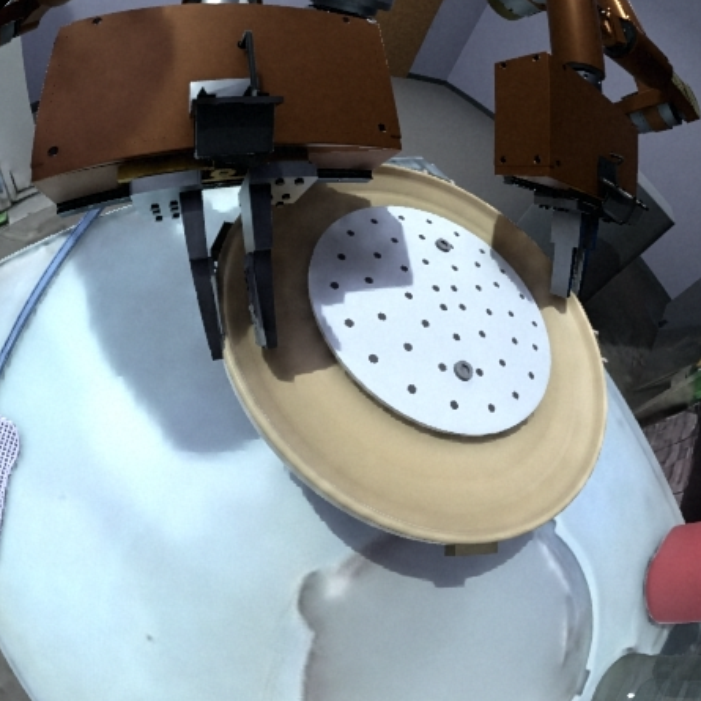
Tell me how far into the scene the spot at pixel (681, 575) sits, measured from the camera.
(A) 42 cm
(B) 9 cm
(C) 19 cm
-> (C)
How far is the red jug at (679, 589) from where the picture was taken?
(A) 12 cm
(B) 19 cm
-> (B)
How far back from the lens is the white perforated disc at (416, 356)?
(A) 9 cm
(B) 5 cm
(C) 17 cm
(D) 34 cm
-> (C)
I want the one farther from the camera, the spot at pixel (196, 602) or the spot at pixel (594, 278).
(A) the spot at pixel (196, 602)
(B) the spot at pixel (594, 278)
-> (B)
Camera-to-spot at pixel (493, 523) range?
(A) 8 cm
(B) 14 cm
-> (B)
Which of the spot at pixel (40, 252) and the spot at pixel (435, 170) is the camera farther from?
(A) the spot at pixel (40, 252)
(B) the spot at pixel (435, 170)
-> (B)
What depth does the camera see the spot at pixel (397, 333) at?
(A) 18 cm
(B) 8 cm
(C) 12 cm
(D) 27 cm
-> (A)
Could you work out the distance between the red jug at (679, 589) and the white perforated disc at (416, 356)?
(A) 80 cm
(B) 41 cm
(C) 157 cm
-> (B)
